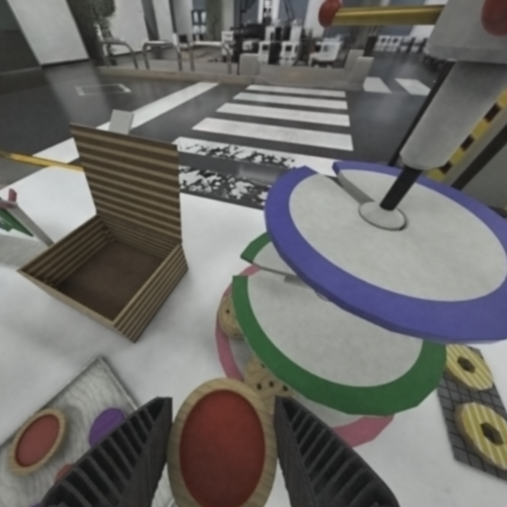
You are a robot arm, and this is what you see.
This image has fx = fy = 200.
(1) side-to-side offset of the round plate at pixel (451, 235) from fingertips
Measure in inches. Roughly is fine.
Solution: 5 inches right
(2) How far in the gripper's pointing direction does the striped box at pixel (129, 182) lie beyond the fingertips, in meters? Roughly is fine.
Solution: Roughly 0.23 meters
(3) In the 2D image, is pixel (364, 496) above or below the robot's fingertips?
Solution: Below
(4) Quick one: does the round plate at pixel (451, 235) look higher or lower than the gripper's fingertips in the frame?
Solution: Higher
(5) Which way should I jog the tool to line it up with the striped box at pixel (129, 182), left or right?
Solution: Left
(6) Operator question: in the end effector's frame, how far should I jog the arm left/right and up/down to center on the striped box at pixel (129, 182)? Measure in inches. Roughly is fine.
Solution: 6 inches left; 6 inches up
